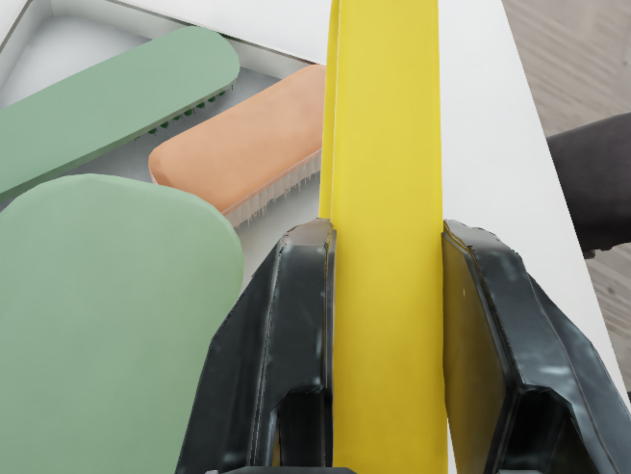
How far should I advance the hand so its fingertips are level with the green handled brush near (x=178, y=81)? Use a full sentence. For the fingertips to be even with the green handled brush near (x=178, y=81), the arm must advance 12.3cm.
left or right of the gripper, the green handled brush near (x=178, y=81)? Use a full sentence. To line up with the green handled brush near (x=178, y=81), the gripper must shift left.
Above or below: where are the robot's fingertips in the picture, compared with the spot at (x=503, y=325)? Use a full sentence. The robot's fingertips appear above the spot at (x=503, y=325) in the picture.
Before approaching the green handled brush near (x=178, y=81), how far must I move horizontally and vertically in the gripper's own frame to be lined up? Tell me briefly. It's 7.4cm left and 1.0cm down.
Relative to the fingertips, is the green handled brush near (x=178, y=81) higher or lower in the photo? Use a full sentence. In the photo, the green handled brush near (x=178, y=81) appears higher than the fingertips.
